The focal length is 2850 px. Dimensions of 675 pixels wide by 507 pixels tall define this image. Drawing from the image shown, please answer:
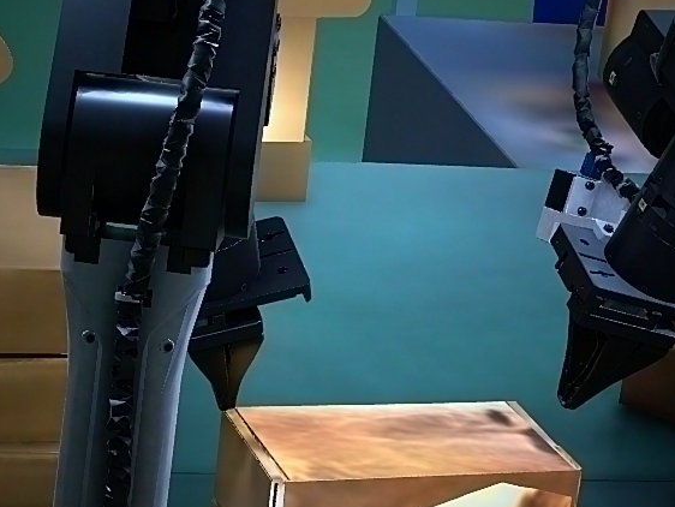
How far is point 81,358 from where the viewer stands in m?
1.206

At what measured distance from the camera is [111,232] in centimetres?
122.6

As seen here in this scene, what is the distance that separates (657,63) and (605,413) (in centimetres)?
53.4

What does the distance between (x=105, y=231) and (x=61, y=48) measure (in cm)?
8.2

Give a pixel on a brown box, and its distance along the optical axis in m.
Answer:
(296, 506), 1.591 m

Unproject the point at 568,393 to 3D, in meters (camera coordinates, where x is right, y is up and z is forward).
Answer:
(0.137, -0.083, 1.687)

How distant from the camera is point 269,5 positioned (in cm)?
121.8

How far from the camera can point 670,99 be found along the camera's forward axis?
1578mm

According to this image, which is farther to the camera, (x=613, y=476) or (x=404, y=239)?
(x=404, y=239)

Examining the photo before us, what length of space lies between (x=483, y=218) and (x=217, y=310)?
958 mm

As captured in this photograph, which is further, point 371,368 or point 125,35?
point 371,368

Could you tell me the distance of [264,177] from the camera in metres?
2.444

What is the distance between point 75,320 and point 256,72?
0.425ft

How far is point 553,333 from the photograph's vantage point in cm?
221.3

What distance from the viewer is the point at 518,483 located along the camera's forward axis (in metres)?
1.632

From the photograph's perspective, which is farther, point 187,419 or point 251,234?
point 187,419

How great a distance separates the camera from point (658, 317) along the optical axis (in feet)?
5.336

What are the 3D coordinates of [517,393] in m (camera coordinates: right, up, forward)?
(0.131, -0.102, 2.081)
